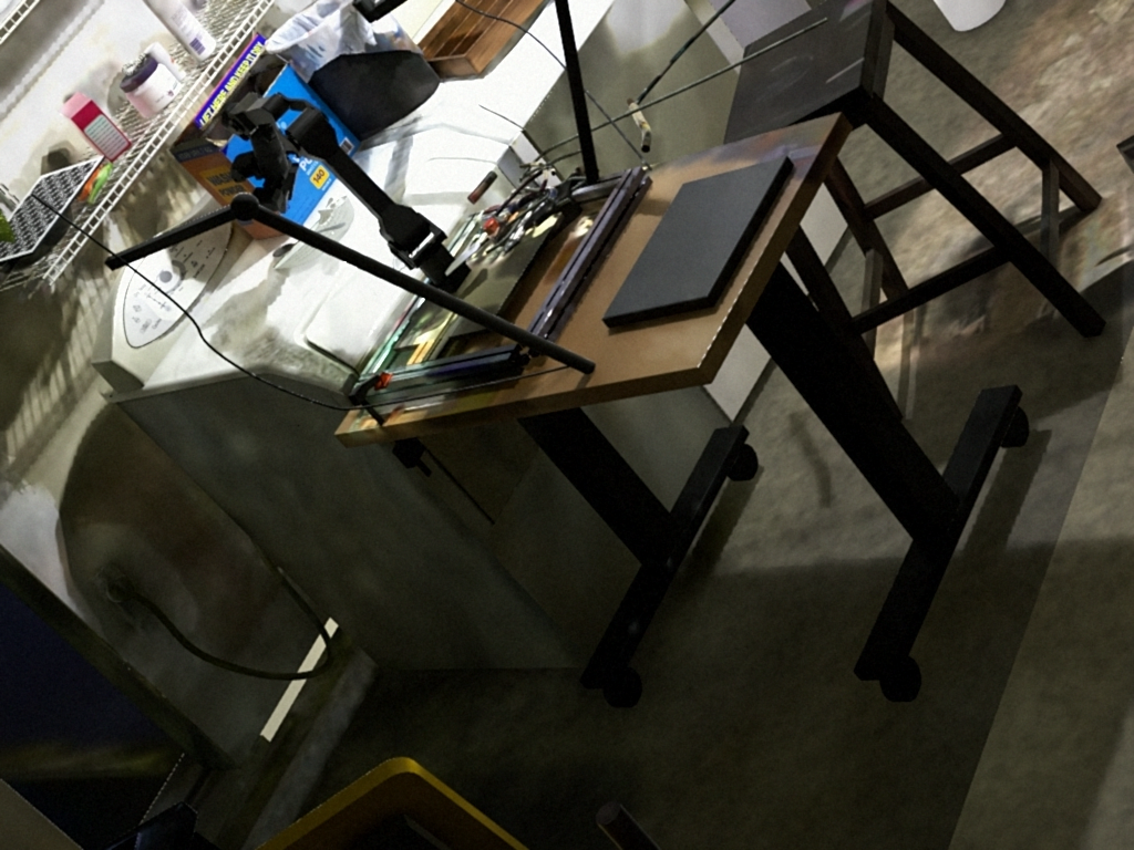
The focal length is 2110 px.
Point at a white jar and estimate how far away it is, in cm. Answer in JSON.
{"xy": [166, 92], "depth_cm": 448.0}
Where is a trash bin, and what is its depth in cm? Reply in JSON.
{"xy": [351, 68], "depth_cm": 438.4}
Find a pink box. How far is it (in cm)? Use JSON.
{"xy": [105, 143], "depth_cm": 441.7}
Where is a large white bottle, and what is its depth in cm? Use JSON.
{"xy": [175, 9], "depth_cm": 451.9}
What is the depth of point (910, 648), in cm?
362.6
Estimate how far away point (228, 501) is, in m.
4.485
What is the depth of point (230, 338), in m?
4.163
